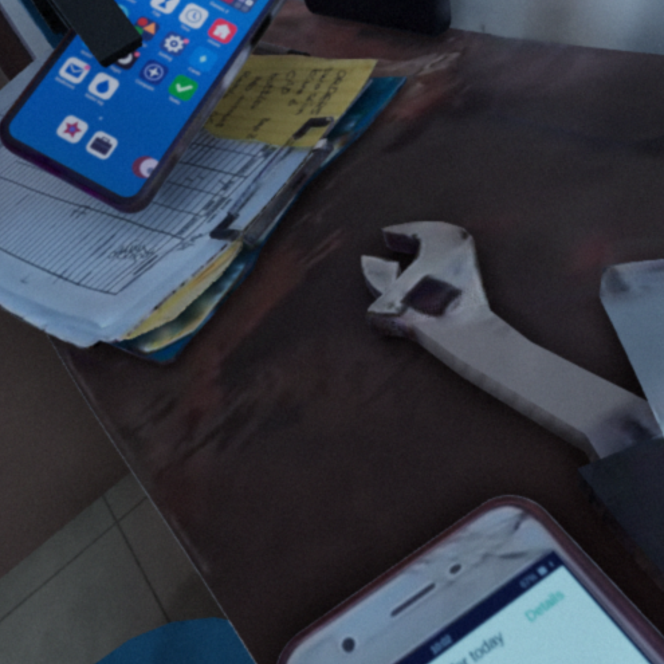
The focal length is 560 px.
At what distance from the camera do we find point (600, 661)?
0.11 meters

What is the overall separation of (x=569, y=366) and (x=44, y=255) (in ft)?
0.88

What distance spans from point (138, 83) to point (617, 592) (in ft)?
0.91

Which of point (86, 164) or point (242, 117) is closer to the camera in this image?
point (86, 164)

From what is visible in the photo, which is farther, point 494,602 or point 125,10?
point 125,10

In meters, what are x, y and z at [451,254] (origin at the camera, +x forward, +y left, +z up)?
(0.205, -0.044, 0.029)

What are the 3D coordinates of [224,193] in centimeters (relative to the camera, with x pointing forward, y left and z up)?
(28.8, 5.5, 7.1)

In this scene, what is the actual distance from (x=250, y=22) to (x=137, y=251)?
0.13m

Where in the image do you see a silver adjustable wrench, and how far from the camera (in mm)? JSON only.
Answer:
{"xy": [446, 283], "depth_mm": 196}

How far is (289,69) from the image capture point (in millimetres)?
341

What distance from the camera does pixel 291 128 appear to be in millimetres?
307

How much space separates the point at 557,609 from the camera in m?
0.12

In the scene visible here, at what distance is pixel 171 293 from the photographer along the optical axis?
0.24 m

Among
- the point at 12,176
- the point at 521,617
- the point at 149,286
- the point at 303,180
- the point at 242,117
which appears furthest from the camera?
the point at 12,176

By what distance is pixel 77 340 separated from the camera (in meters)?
0.24

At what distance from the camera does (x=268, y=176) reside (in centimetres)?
28.6

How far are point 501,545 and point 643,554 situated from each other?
0.102 ft

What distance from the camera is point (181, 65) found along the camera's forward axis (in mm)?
273
